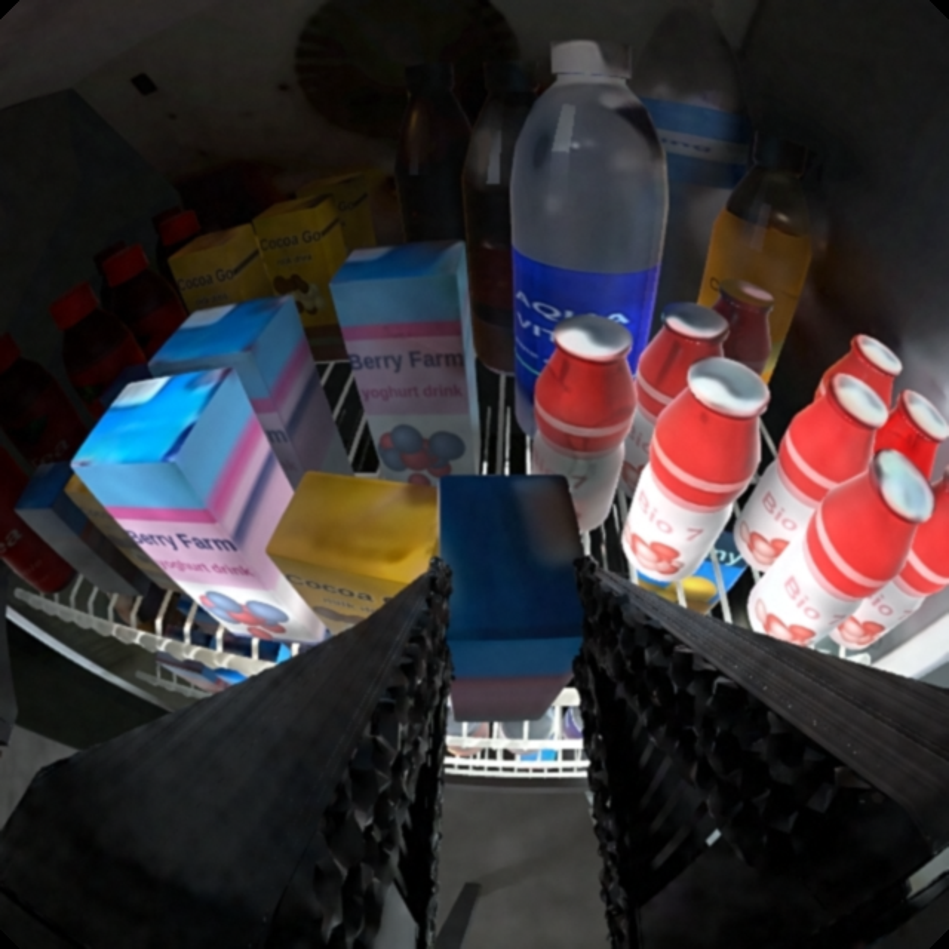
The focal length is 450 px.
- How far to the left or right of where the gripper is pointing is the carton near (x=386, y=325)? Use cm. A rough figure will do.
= 4 to the left
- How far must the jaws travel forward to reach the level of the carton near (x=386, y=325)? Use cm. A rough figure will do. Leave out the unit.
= 10
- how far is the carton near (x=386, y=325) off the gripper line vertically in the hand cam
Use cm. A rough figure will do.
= 5 up
